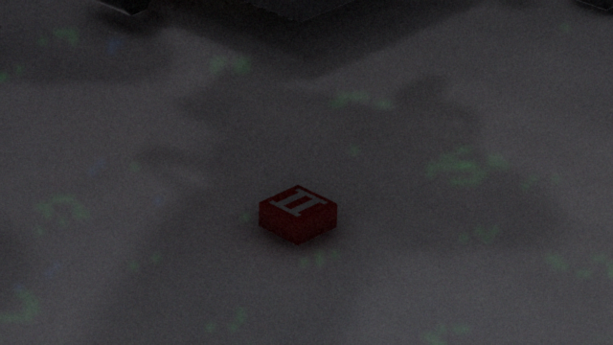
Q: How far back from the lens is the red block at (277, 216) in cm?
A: 61.6
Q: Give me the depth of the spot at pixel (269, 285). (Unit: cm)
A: 59.7
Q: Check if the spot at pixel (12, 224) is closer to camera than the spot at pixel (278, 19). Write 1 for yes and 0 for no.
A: 1
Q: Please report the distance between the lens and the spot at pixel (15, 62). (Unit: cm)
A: 71.7
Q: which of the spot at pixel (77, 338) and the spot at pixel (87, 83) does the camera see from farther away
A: spot at pixel (87, 83)
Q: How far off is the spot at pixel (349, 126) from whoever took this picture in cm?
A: 68.2
